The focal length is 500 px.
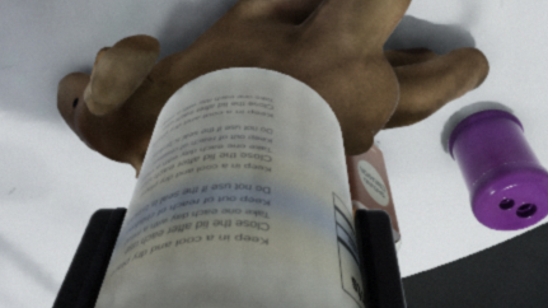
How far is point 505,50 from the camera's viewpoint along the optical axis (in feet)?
0.875

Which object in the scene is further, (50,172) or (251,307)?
(50,172)

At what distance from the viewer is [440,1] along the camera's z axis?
25.1cm

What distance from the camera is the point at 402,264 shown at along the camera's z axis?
38.8 cm

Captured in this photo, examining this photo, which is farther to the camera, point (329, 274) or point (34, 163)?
point (34, 163)

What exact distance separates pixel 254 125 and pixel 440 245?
1.034 feet

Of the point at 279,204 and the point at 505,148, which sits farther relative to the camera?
the point at 505,148

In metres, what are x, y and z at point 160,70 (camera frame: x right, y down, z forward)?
(-0.056, -0.041, 0.248)

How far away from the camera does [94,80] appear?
18.7 cm

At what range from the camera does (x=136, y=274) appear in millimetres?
74

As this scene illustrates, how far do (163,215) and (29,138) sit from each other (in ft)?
0.897

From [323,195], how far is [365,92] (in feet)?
0.352

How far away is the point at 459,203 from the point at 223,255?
305 mm

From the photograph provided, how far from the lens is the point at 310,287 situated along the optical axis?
72 millimetres

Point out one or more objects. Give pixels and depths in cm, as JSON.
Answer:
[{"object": "purple plastic container", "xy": [483, 134], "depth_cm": 28.0}]

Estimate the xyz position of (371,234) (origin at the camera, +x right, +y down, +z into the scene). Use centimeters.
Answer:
(1.8, 1.5, 9.1)

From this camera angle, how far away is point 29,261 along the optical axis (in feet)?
1.305

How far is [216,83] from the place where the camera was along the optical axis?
10.7cm
